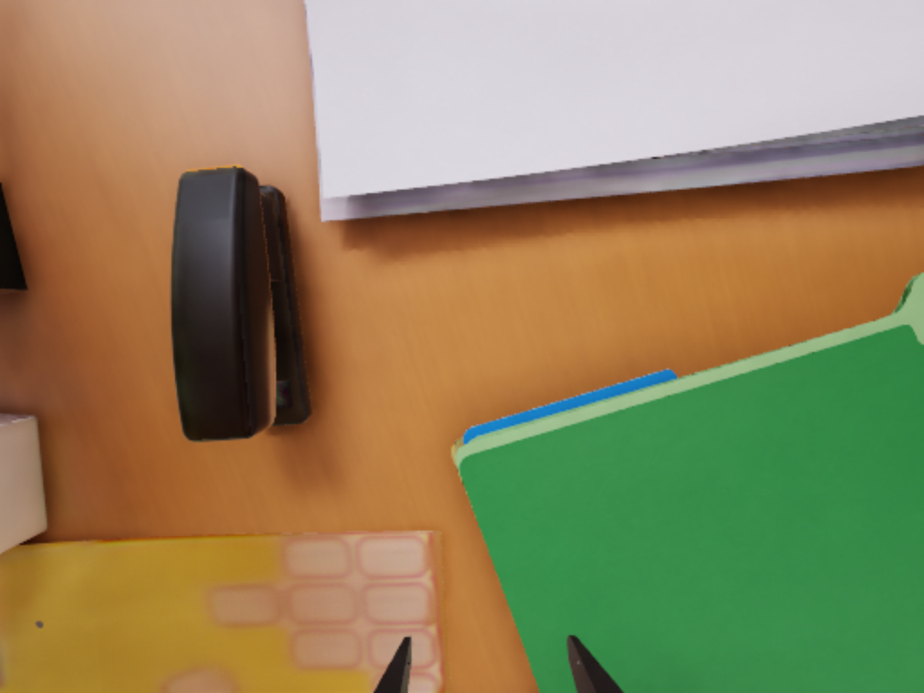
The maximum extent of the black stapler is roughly 11.5 cm.
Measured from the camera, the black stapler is 14.7 cm away.
